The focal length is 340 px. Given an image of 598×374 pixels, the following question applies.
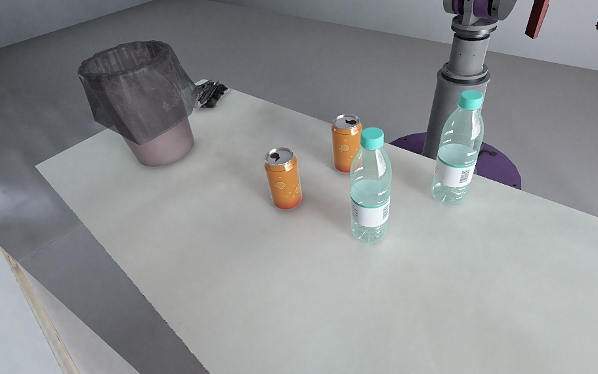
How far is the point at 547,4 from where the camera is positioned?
17.93 inches

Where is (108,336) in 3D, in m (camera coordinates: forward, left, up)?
(1.373, 0.766, -0.597)

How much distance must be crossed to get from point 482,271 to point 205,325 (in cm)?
44.6

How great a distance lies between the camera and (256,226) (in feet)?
2.213

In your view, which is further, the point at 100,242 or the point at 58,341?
the point at 100,242

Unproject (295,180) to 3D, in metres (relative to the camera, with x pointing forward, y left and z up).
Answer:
(0.651, 0.008, 0.013)

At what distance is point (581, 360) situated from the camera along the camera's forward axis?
1.466 feet

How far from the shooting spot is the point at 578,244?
568 mm

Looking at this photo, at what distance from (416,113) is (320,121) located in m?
1.587

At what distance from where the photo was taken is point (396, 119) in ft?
7.445

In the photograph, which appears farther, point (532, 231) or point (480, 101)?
point (532, 231)

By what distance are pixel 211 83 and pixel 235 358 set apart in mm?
830

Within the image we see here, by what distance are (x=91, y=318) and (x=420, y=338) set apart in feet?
4.777

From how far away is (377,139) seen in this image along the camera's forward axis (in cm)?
47.5

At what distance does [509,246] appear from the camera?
580mm

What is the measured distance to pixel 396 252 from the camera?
595 mm
